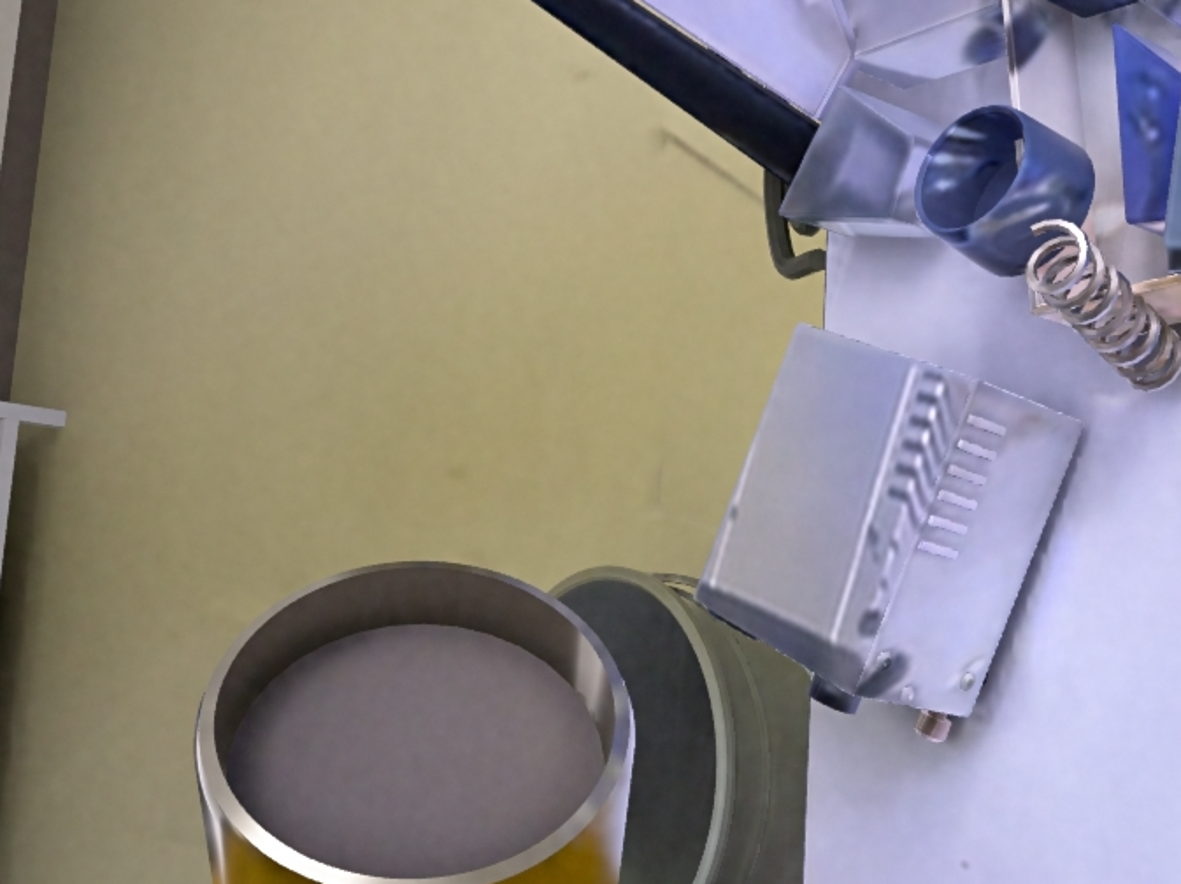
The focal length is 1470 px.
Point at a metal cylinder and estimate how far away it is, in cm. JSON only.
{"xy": [478, 839], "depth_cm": 6.8}
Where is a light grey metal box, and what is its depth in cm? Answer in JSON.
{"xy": [864, 518], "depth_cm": 31.0}
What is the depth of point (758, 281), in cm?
149.6
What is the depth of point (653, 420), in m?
1.59
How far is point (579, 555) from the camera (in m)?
1.66
